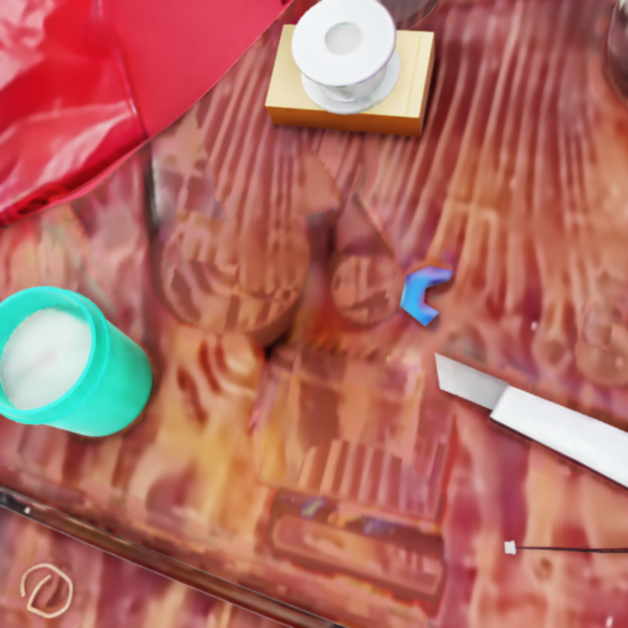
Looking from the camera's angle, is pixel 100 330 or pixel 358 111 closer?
pixel 100 330

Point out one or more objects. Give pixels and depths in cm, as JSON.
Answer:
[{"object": "white spool", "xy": [356, 47], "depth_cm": 36.8}, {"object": "green cup", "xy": [39, 324], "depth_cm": 34.0}, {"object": "white utility knife", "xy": [609, 450], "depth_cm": 32.4}, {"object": "rubber band", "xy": [37, 588], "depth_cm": 34.8}, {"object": "long dark brush", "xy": [223, 589], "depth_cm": 32.8}, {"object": "small blue clip", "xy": [413, 289], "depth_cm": 36.6}]

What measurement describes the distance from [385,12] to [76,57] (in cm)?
17.7

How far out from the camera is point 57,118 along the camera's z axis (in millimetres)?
406

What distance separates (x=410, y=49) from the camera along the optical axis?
1.284 ft

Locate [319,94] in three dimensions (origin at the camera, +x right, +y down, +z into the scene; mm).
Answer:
(3, -122, 393)

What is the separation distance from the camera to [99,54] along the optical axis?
1.329ft

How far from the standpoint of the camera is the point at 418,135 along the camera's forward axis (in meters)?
0.398

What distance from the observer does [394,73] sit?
0.388 metres

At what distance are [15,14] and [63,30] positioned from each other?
27 mm

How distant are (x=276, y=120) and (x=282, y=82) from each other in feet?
0.074

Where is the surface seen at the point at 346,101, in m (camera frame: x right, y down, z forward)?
(0.018, -0.117, 0.388)

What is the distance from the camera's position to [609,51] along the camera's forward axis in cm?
38.7

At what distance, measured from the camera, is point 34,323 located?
1.118 ft

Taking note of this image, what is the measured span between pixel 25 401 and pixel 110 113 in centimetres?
18.2

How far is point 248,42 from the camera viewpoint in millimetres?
438

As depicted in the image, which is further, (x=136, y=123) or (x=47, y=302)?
(x=136, y=123)

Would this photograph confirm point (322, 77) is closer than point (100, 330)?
No
